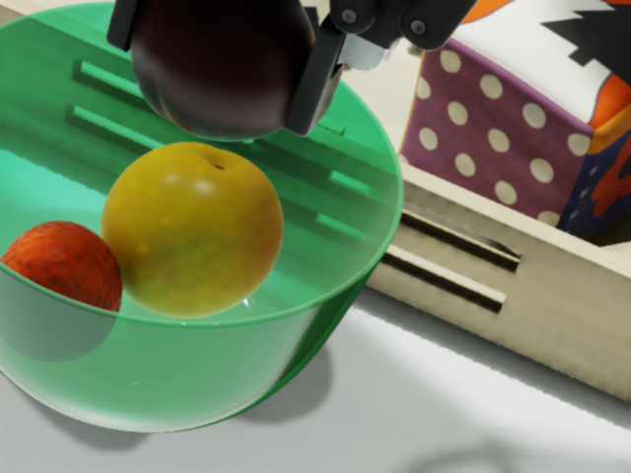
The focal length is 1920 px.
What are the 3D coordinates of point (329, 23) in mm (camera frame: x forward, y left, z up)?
(524, -4, 58)

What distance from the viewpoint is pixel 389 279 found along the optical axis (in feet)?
2.272

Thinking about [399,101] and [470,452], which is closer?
[470,452]

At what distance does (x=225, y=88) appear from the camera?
0.527 meters

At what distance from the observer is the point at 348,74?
0.781m

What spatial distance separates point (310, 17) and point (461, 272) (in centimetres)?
14.4

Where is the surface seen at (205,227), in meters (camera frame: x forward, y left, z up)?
(0.621, 0.036, 0.003)

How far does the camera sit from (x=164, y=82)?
532 millimetres

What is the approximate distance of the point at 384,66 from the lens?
2.593 ft

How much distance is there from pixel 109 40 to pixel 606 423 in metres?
0.238

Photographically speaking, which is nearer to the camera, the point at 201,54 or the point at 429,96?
the point at 201,54

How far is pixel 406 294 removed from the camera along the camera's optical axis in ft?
2.275

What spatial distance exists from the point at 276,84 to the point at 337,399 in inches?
6.28

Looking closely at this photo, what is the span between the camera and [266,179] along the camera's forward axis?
64.7cm

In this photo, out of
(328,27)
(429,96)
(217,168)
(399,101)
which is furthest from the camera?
(399,101)

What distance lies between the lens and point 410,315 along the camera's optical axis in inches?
27.31

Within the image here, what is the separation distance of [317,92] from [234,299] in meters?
0.127
